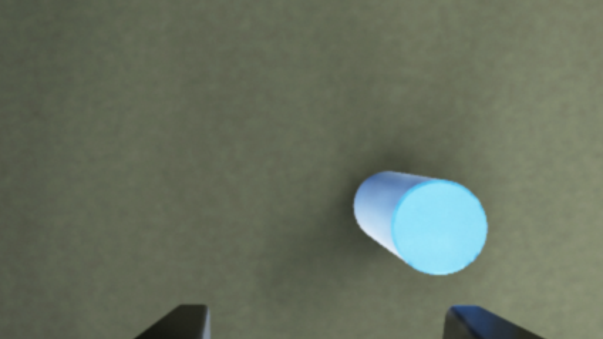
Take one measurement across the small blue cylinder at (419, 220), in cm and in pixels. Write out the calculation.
True size ≈ 1.5 cm
Endpoints: (412, 266), (426, 178)
Size in the image = √((426 − 412)² + (266 − 178)²) = 89 px
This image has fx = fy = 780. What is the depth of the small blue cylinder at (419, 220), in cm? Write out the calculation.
Depth = focal length × true size / size in the image = 780 × 1.5 / 89 = 13.1 cm
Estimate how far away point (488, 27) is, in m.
0.175
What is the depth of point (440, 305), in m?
0.185
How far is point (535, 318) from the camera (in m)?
0.185
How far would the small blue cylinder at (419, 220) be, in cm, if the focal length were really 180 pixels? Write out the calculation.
Depth = focal length × true size / size in the image = 180 × 1.5 / 89 = 3.0 cm
